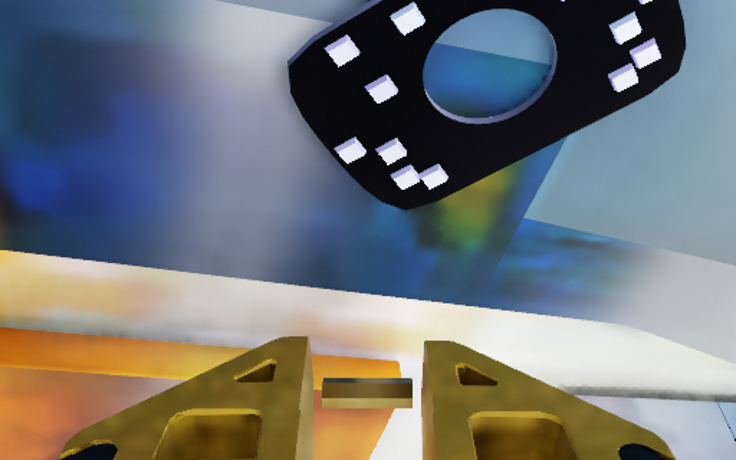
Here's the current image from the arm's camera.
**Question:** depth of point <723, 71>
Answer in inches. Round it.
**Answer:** 6 inches

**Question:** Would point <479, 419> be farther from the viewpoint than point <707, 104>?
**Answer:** no

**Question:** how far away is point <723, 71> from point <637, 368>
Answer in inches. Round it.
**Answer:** 3 inches

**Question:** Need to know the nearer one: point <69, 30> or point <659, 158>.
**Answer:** point <69, 30>

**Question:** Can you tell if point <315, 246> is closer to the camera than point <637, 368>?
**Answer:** yes

